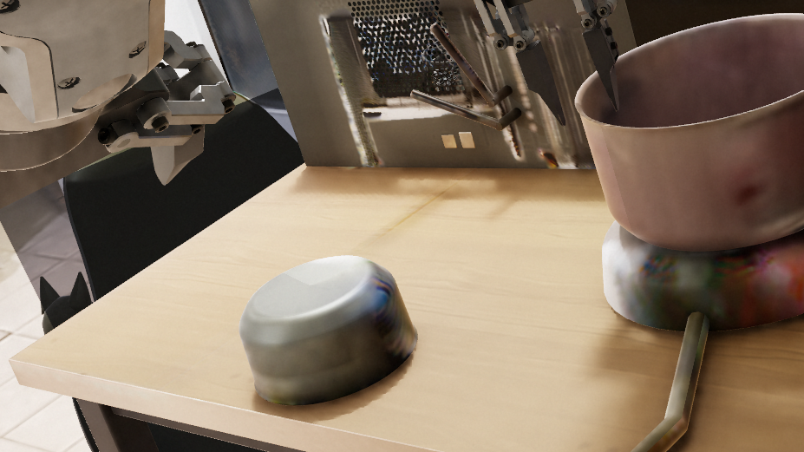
**I'm about to grab the round metal container at (303,312). How wide is it? No need to be exact. Say it as you would aloud.**
twelve centimetres

**In this picture, how far from the camera is the round metal container at (303,312)? No need to be exact. Say it as you would aloud.**
one hundred three centimetres

